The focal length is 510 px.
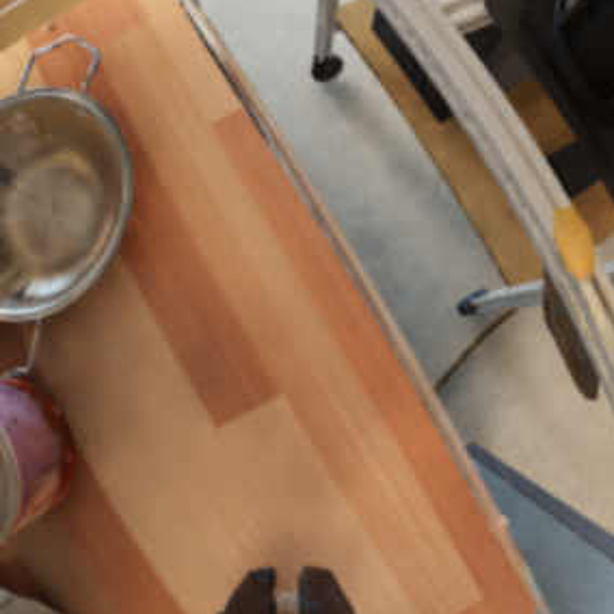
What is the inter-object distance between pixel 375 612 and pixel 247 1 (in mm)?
871

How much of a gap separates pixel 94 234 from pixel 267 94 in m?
0.624

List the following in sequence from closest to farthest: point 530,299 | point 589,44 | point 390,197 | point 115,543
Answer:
point 589,44, point 115,543, point 530,299, point 390,197

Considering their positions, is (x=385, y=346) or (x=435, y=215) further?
(x=435, y=215)

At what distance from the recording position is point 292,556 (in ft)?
0.652

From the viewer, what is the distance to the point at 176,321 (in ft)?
0.667

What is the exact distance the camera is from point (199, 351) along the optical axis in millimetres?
203

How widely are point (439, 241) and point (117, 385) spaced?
622 mm

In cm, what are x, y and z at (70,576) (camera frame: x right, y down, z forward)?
(-10.7, 12.5, 19.5)

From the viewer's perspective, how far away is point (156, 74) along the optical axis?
20.9 cm

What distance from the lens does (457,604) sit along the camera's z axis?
0.199 metres

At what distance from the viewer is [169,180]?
0.206 metres

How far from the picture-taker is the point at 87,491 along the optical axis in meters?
0.198

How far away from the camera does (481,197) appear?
0.573 m

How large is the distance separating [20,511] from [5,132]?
15.7 cm

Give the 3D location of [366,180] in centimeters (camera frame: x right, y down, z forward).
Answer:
(8.9, -18.8, 74.4)

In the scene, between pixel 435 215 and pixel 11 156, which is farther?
pixel 435 215

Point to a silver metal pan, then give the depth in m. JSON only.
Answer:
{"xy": [16, 197], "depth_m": 0.203}
